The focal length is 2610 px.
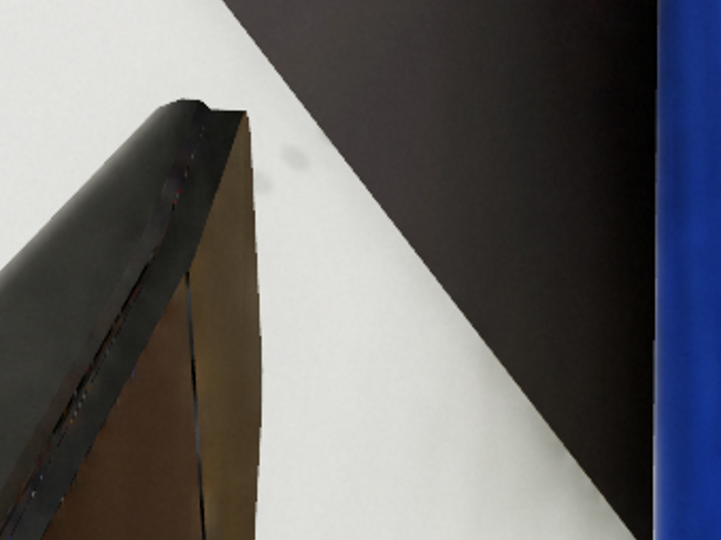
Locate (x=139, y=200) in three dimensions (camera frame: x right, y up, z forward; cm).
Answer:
(-0.7, 0.2, 8.2)

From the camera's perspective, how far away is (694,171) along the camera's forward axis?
0.139 metres

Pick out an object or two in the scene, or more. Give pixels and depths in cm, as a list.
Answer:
- blue spudger stick (696, 411): 14.8 cm

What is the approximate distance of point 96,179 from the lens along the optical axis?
3.30 inches

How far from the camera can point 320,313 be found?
0.158 m

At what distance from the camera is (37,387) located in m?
0.070

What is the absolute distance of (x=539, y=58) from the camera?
0.468ft

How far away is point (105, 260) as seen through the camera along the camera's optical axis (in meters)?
0.078

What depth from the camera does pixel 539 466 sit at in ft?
0.535

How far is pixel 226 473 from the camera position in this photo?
86 millimetres

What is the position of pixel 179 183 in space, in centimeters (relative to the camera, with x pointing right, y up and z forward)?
(-0.6, 0.3, 8.4)
